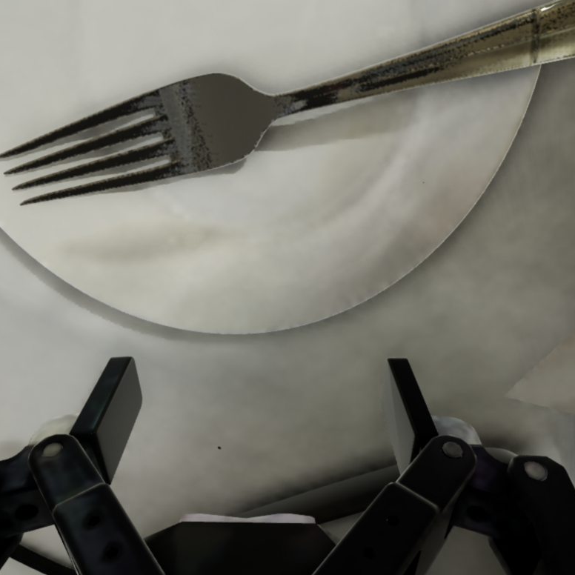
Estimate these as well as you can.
[request] In this image, which is closer: the spot at pixel 29,422 or the spot at pixel 426,146?
[reply] the spot at pixel 426,146
[request] Please tell me whether the spot at pixel 481,183 or the spot at pixel 179,484 is farther from the camera.
[reply] the spot at pixel 179,484
[request] Am I right that the spot at pixel 176,414 is closer to the camera than the spot at pixel 450,170, or not?
[reply] nope
